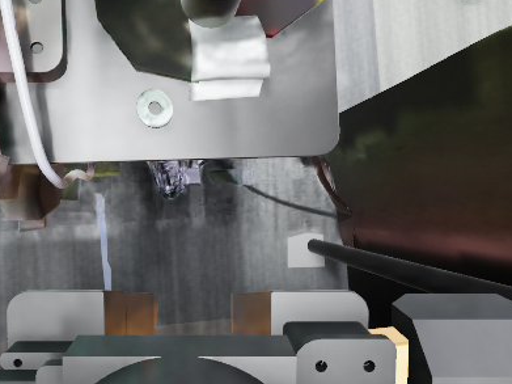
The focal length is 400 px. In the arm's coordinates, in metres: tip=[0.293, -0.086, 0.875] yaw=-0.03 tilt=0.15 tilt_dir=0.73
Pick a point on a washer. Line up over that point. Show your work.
Washer: at (143, 101)
Spot straight below the gripper: (166, 219)
Error right in the image ≈ -0.026 m
Error up in the image ≈ 0.102 m
Image right, in the arm's axes = (cos(yaw), sin(yaw)) = (cos(-0.03), sin(-0.03)) = (1.000, -0.030)
Image up, in the arm's axes = (-sin(yaw), cos(yaw)) = (0.030, 1.000)
Move = error right · image right + error up · image up = -0.026 · (1.000, -0.030) + 0.102 · (0.030, 1.000) = (-0.023, 0.103) m
New position = tip + move = (0.293, -0.086) + (-0.023, 0.103) = (0.270, 0.017) m
Length of the move = √((-0.023)² + 0.103²) = 0.106 m
Lined up already (within 0.02 m)? 0.106 ≥ 0.02, so no
